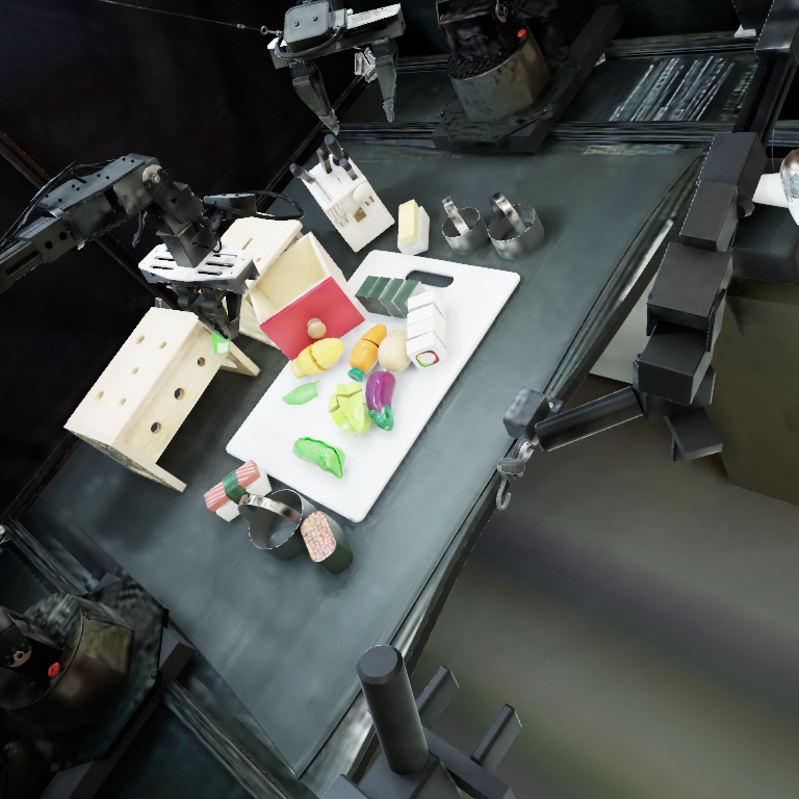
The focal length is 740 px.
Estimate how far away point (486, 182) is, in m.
1.057
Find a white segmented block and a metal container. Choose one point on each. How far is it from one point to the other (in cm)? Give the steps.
White segmented block: at (422, 350), depth ~ 86.2 cm
Metal container: at (261, 520), depth ~ 87.0 cm
Offset across the image ~ 27.6 cm
Depth offset = 87.0 - 86.2 = 0.8 cm
Distance = sqrt(offset across the image**2 + depth offset**2) = sqrt(27.6**2 + 0.8**2) = 27.6 cm
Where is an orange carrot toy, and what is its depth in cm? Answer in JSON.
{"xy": [365, 353], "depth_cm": 91.7}
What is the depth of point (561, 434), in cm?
56.8
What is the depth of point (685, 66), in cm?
98.8
